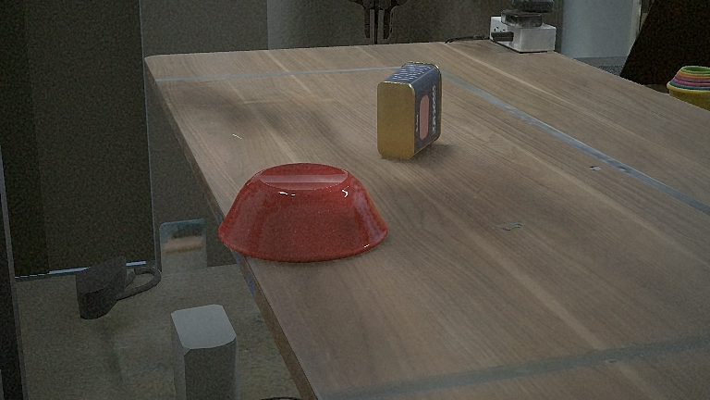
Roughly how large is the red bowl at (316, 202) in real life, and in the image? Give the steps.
Real size ≈ 14.3 cm
Edge pixels: (227, 212), (379, 212)
Apparent size = 379 - 227 = 152 px
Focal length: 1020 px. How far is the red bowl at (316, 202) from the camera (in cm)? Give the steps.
Depth = focal length * real size / apparent size = 1020 * 14.3 / 152 = 96.0 cm
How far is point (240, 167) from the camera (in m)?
1.186
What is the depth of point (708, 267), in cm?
90.5
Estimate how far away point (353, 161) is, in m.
1.209
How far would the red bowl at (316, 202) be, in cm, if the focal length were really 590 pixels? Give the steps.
Depth = focal length * real size / apparent size = 590 * 14.3 / 152 = 55.5 cm
